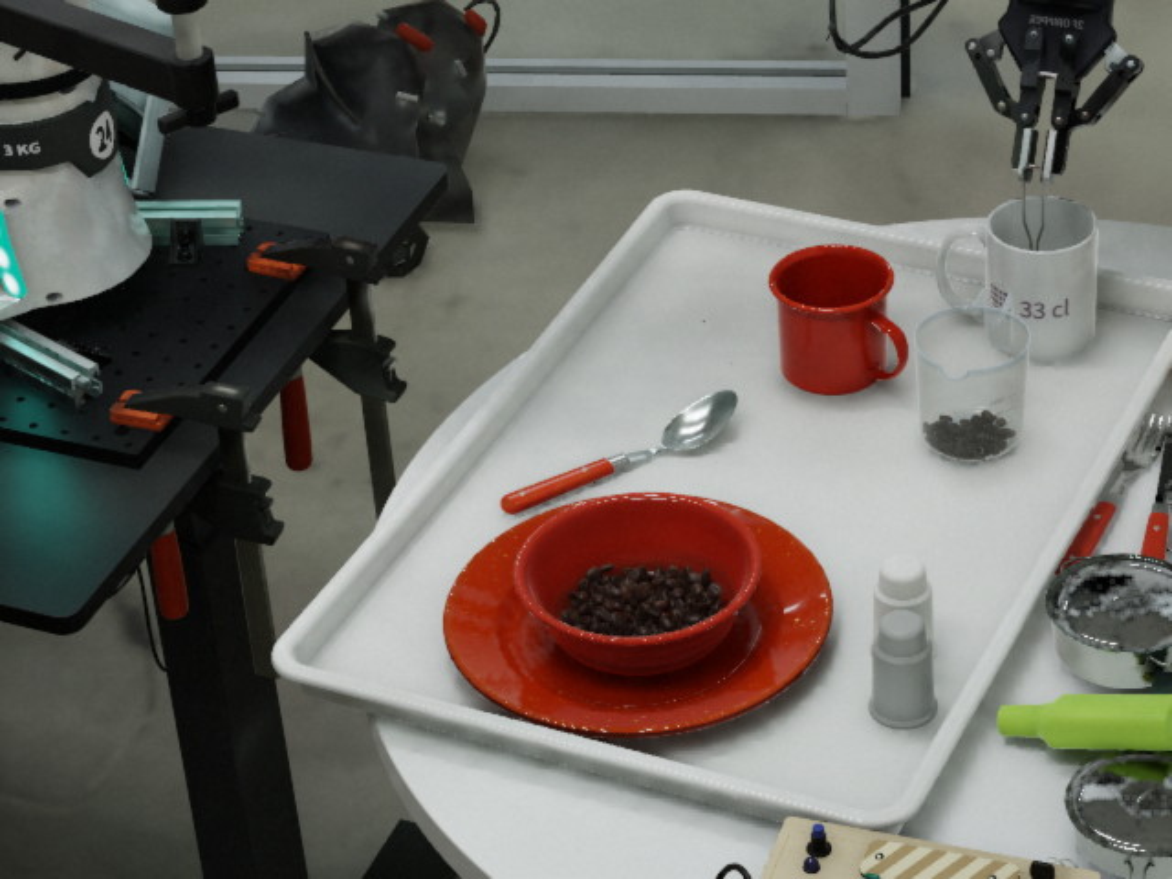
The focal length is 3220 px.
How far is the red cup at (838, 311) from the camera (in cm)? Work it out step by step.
Physical size ≈ 11.4 cm
Opposite edges: (829, 243), (849, 393)
Apparent size = sqrt((849 - 829)^2 + (393 - 243)^2) = 151 px
Depth = focal length * physical size / apparent size = 3220 * 11.4 / 151 = 243.1 cm
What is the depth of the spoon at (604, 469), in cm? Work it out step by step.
Physical size ≈ 18.7 cm
Opposite edges: (513, 514), (737, 404)
Apparent size = sqrt((737 - 513)^2 + (514 - 404)^2) = 250 px
Depth = focal length * physical size / apparent size = 3220 * 18.7 / 250 = 240.9 cm
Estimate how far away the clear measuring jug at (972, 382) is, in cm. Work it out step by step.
Physical size ≈ 11.2 cm
Opposite edges: (972, 306), (972, 461)
Apparent size = 461 - 306 = 155 px
Depth = focal length * physical size / apparent size = 3220 * 11.2 / 155 = 232.7 cm
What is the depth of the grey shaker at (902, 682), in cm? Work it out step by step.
Physical size ≈ 7.9 cm
Opposite edges: (902, 610), (902, 730)
Apparent size = 730 - 610 = 120 px
Depth = focal length * physical size / apparent size = 3220 * 7.9 / 120 = 212.0 cm
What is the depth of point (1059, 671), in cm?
209.7
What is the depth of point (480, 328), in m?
3.81
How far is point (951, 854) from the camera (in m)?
1.92
